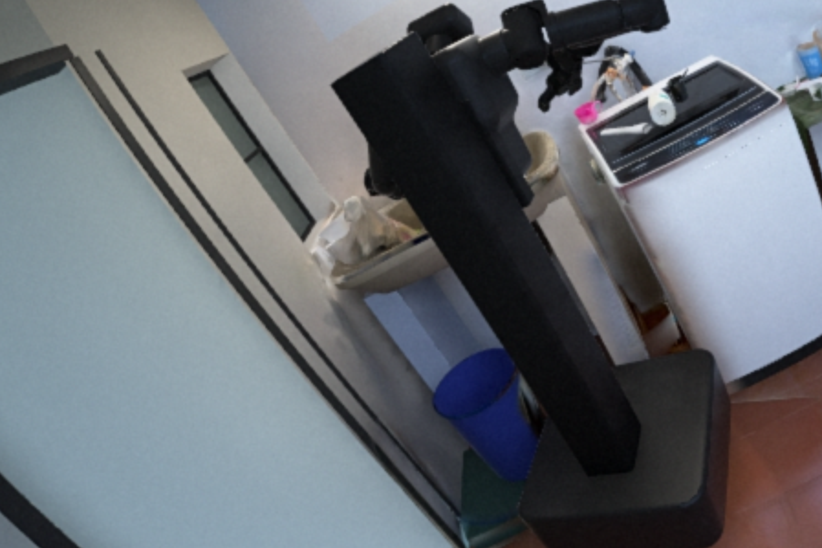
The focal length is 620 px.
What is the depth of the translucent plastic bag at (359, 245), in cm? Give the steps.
Real size ≈ 21.7 cm
Edge pixels: (345, 263), (384, 214)
Size in pixels = √((384 - 345)² + (263 - 214)²) = 63 px
Distance from the camera = focal length · real size / size in pixels = 620 · 21.7 / 63 = 213.6 cm
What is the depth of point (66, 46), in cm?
126.2
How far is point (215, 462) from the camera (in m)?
2.043
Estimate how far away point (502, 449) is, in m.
2.127
